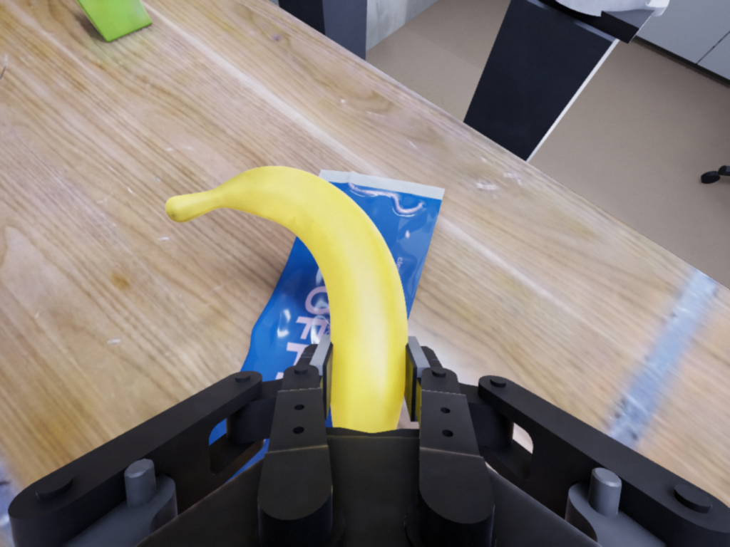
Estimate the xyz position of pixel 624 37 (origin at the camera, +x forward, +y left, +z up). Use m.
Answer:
(0.377, -0.313, 0.285)

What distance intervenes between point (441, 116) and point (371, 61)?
158.7 centimetres

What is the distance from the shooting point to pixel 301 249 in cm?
26.3

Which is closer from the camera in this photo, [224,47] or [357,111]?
[357,111]

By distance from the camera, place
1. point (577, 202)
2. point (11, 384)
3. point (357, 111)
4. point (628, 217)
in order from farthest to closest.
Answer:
point (628, 217), point (357, 111), point (577, 202), point (11, 384)

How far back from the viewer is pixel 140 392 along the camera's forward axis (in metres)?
0.224

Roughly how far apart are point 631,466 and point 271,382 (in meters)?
0.100

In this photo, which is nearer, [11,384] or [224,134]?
[11,384]

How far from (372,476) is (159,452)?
0.160 ft

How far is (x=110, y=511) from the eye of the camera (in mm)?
63

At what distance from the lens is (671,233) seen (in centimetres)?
129.0

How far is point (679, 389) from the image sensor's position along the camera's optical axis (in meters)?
0.234

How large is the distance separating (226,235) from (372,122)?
0.602 feet

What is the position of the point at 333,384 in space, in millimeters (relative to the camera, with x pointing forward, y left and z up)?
(130, 13, -46)

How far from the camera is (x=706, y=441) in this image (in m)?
0.222

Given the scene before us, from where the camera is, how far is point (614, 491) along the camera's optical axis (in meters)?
0.063

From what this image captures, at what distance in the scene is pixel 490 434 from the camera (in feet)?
0.326
